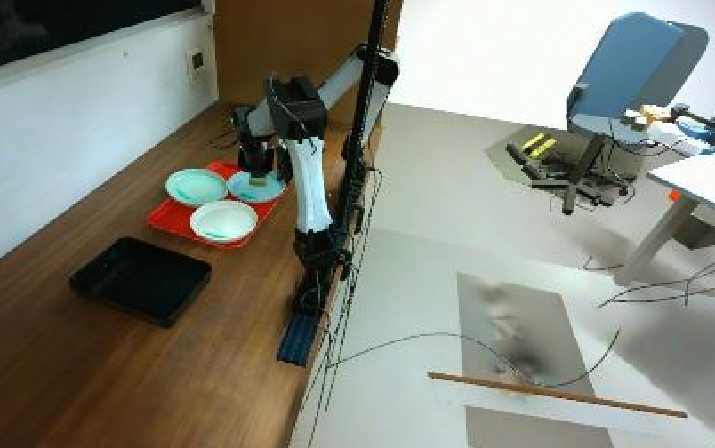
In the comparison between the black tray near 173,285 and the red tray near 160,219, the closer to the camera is the black tray.
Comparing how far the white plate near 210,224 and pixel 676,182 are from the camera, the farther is pixel 676,182.
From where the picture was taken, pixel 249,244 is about 1.017 m away.
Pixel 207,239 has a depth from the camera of 0.980 m.
